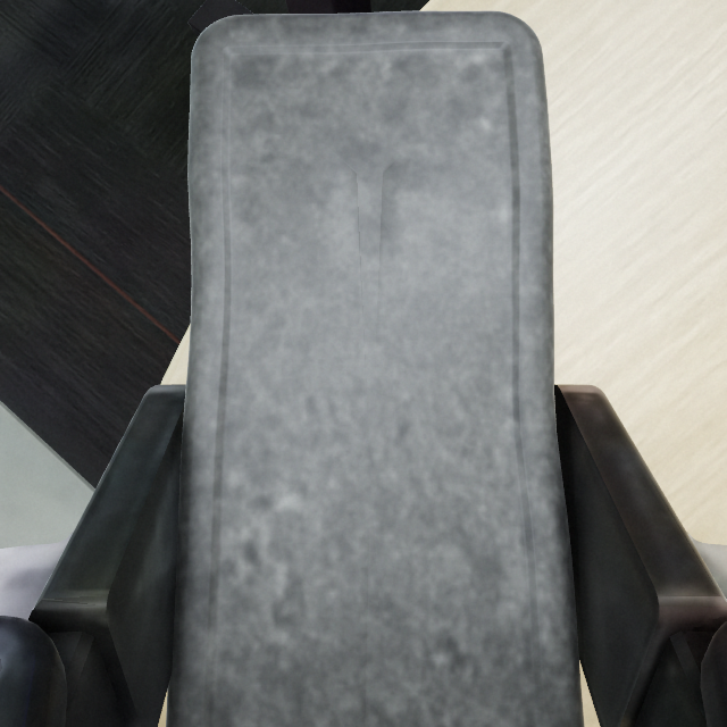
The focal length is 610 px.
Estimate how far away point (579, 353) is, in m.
0.170
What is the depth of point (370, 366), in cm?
7.5
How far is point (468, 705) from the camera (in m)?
0.068
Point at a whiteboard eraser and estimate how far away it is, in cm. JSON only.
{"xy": [349, 134], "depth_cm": 8.0}
